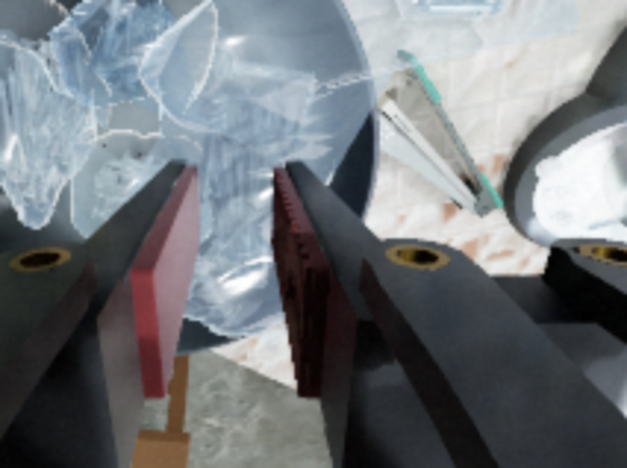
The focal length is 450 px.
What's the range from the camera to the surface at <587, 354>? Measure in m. 0.05 metres
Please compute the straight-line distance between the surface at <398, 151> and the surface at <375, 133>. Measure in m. 0.06 metres
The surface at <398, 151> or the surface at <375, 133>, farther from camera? the surface at <398, 151>
